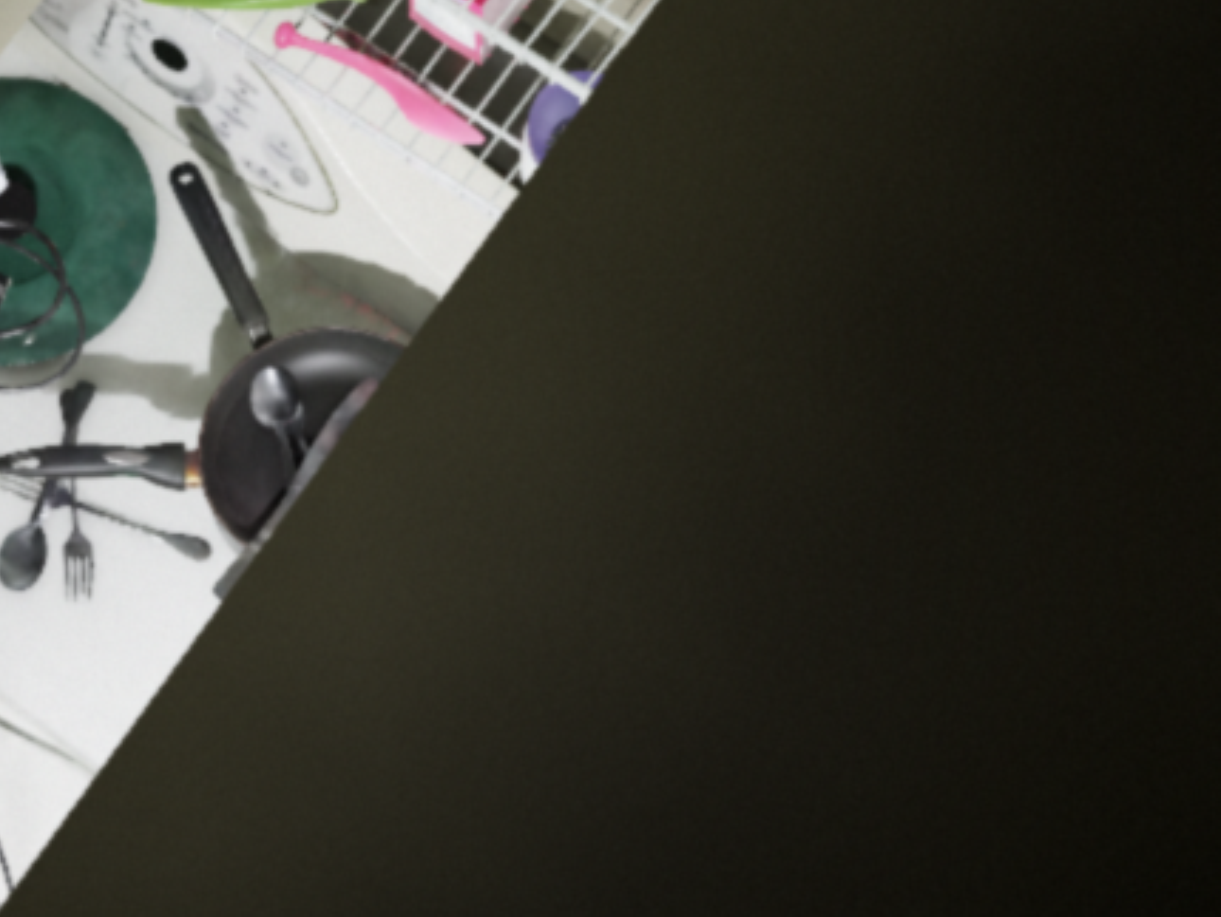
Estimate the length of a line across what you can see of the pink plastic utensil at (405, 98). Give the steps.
True span: about 17.8 cm
Edge pixels: (278, 25), (482, 143)
Span in pixels = sqrt((482 - 278)^2 + (143 - 25)^2) = 236 px
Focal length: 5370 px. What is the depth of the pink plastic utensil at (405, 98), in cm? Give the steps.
Depth = focal length * true span / span in pixels = 5370 * 17.8 / 236 = 405.0 cm
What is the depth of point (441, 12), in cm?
400.4
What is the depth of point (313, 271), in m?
4.328
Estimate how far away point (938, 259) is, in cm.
238.5
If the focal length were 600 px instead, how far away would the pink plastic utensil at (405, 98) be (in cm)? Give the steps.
Depth = focal length * true span / span in pixels = 600 * 17.8 / 236 = 45.3 cm
